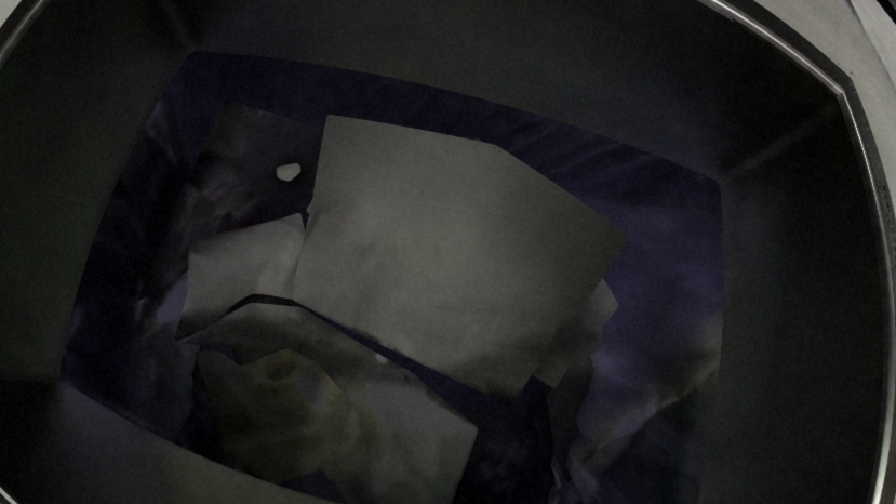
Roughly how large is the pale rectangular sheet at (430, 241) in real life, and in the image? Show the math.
Physical size ≈ 16.7 cm
Edge pixels: (314, 185), (578, 312)
Size in pixels = √((578 − 314)² + (312 − 185)²) = 293 px
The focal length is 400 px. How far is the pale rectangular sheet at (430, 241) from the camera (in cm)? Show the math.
Distance from the camera = focal length × physical size ÷ size in pixels = 400 × 16.7 ÷ 293 = 22.8 cm
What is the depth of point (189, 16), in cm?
11.6
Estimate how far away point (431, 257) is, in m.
0.217
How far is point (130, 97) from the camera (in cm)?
10.9
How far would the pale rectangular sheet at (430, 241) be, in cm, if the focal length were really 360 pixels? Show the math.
Distance from the camera = focal length × physical size ÷ size in pixels = 360 × 16.7 ÷ 293 = 20.5 cm
